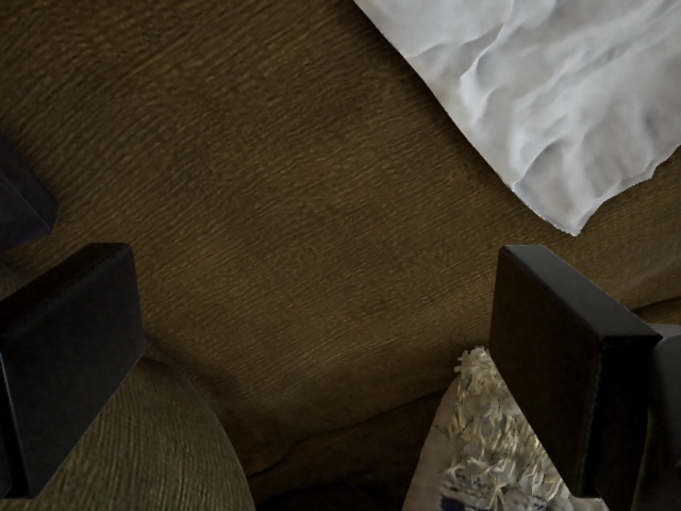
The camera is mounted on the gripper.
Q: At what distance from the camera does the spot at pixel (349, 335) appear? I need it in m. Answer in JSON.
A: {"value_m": 0.347}
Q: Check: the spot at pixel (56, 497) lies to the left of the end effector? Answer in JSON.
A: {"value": true}
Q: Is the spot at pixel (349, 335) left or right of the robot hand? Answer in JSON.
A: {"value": "right"}
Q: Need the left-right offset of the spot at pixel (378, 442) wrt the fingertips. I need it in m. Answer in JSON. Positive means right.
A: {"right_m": 0.038}
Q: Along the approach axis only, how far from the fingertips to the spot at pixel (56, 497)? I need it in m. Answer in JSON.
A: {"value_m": 0.074}
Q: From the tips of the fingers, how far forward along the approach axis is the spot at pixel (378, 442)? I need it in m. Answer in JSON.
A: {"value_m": 0.292}
